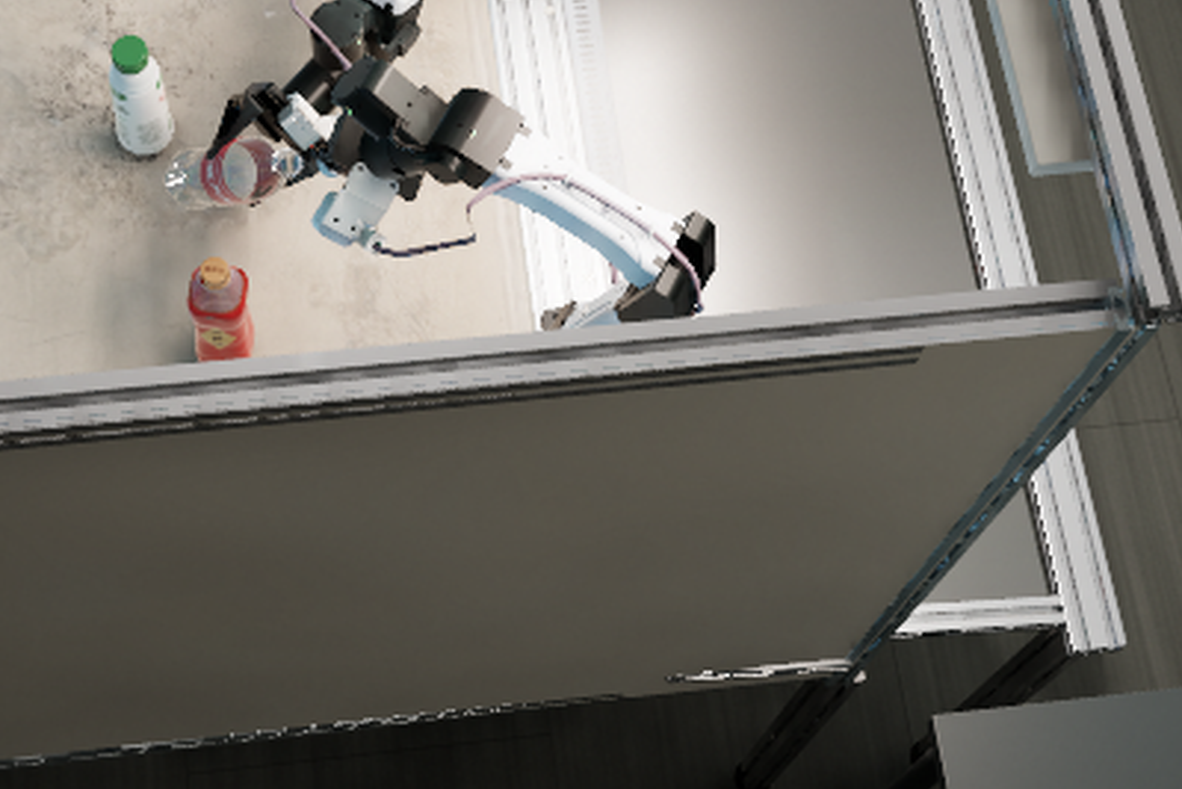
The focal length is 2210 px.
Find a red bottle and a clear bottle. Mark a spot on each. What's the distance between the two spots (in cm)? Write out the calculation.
Red bottle: pixel (214, 338), depth: about 235.1 cm
Clear bottle: pixel (205, 181), depth: about 236.2 cm
Difference in the image plane: about 16.7 cm
Depth difference = 236.2 - 235.1 = 1.1 cm
Total distance = sqrt(difference in the image plane^2 + depth difference^2) = sqrt(16.7^2 + 1.1^2) = 16.7 cm
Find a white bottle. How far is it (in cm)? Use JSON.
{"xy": [131, 107], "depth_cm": 243.9}
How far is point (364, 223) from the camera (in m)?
2.142
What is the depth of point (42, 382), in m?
1.425
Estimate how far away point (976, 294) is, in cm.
148.7
